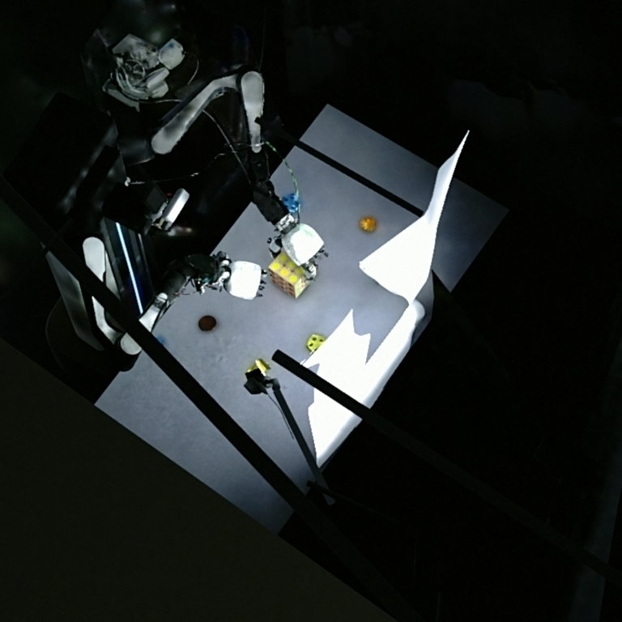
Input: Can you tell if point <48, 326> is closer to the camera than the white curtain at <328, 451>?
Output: No
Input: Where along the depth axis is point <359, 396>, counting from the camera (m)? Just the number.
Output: 4.41
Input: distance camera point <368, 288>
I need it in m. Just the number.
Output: 4.66
